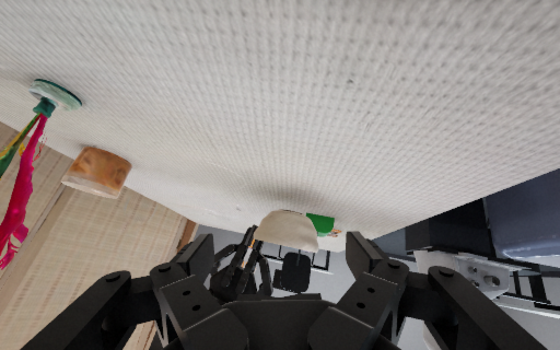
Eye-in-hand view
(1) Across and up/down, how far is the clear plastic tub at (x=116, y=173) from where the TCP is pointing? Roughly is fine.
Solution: 29 cm to the left, 1 cm up
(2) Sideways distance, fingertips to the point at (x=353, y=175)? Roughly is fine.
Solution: 9 cm to the right
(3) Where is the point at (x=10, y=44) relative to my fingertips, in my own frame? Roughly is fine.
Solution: 23 cm to the left, 15 cm up, 6 cm forward
